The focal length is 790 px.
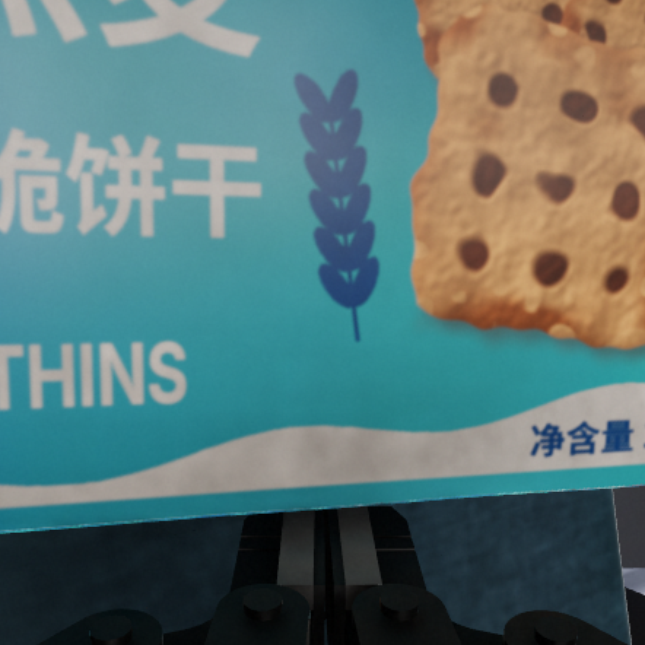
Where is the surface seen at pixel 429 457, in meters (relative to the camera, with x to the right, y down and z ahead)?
(0.017, 0.021, 0.124)

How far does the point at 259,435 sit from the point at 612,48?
0.083 m

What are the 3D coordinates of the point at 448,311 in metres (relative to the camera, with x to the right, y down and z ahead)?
(0.020, -0.002, 0.123)

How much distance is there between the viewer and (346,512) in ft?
0.413

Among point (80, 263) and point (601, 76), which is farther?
point (601, 76)

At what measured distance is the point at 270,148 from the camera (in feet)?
0.374

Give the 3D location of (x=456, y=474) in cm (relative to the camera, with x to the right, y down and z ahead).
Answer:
(2.1, 2.5, 12.6)

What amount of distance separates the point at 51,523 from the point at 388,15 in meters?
0.088

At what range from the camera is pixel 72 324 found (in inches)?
4.23

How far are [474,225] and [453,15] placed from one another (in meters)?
0.031

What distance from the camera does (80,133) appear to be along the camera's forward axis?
106 millimetres

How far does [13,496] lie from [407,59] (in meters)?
0.085

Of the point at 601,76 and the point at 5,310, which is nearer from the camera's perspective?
the point at 5,310

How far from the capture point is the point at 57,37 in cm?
10.5

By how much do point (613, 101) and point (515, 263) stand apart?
0.101 feet

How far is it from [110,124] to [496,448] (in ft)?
0.251

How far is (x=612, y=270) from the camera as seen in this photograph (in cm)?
13.1

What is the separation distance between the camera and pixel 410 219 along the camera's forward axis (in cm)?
12.1

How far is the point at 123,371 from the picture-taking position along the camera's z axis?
0.110 meters

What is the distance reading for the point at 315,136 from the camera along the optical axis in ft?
0.380
